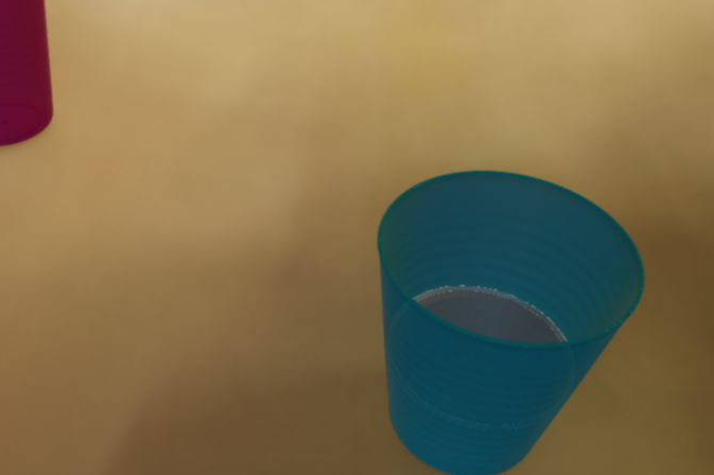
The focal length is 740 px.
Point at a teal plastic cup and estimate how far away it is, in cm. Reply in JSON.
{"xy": [460, 362], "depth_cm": 19.8}
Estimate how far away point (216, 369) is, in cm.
28.3
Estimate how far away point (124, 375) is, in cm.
28.0
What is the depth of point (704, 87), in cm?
45.0
